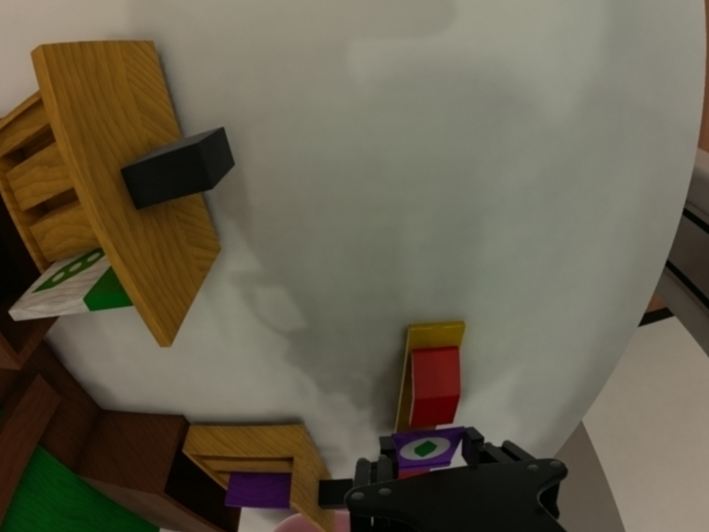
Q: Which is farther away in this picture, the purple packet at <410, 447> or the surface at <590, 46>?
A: purple packet at <410, 447>
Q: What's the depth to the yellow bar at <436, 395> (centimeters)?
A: 15.9
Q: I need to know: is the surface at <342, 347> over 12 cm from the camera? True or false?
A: true
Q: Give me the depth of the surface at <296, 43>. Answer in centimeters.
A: 9.5
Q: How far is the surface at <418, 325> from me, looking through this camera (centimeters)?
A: 16.2
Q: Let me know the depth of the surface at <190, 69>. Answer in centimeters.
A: 9.6
